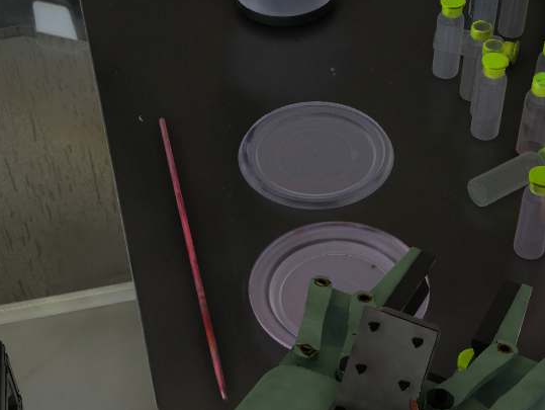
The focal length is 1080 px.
From the camera's viewpoint, the closer of the spot at pixel (99, 11) and the translucent lid located at (315, 143) is the translucent lid located at (315, 143).
The image puts the spot at pixel (215, 269) at a depth of 640mm.
From the viewpoint of this photo, the spot at pixel (201, 266) is 642mm away.
Given the spot at pixel (240, 5) and the spot at pixel (527, 400), the farther one from the lens is the spot at pixel (240, 5).
